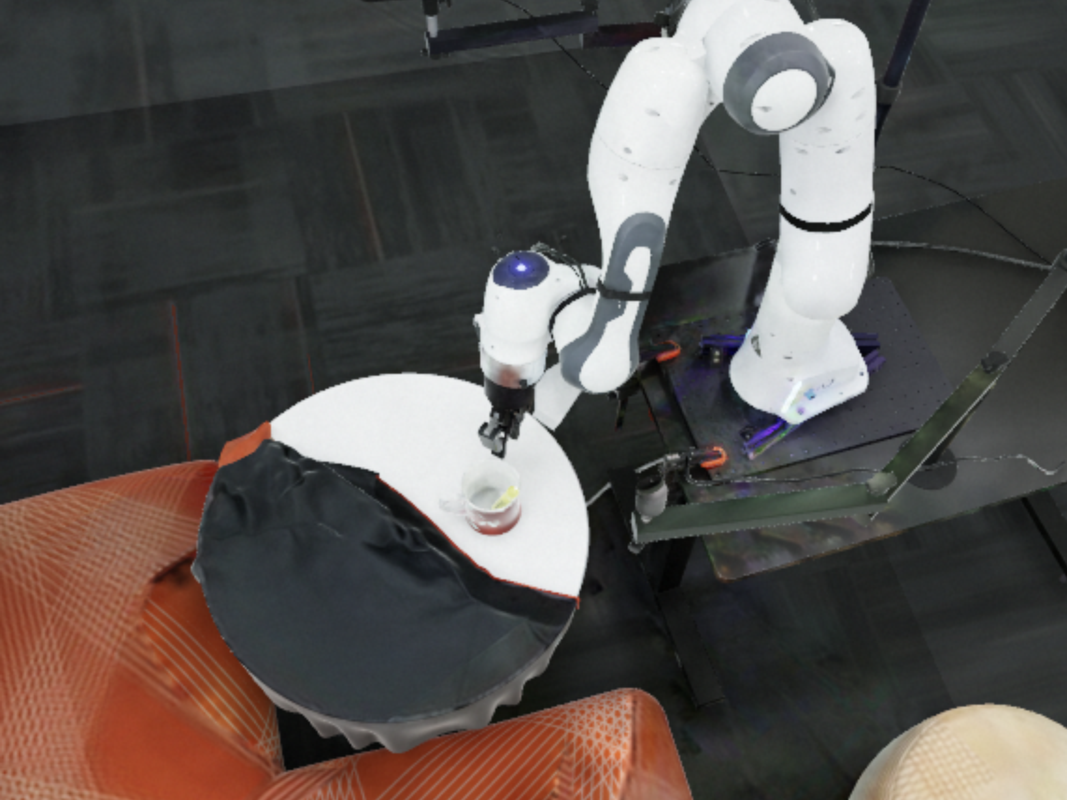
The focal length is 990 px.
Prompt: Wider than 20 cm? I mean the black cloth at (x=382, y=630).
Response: Yep

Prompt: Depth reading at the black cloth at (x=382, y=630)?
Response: 148 cm

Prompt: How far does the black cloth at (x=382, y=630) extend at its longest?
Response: 57 cm

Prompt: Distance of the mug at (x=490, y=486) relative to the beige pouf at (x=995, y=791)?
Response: 101 cm

